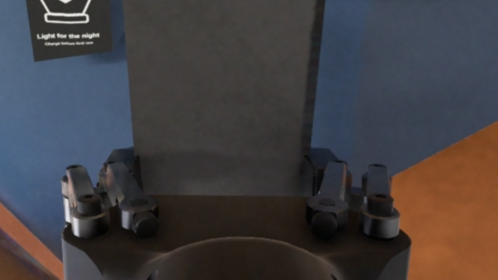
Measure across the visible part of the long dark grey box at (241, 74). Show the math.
True size ~ 7.2 cm
Edges: (128, 74), (317, 74)
Size in pixels = 317 - 128 = 189 px
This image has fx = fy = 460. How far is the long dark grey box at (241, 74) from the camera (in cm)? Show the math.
Depth = focal length * true size / size in pixels = 460 * 7.2 / 189 = 17.5 cm
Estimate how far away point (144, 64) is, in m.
0.173
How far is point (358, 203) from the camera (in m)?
0.165
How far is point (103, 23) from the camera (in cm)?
39.8
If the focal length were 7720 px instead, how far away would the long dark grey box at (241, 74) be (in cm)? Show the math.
Depth = focal length * true size / size in pixels = 7720 * 7.2 / 189 = 294.1 cm
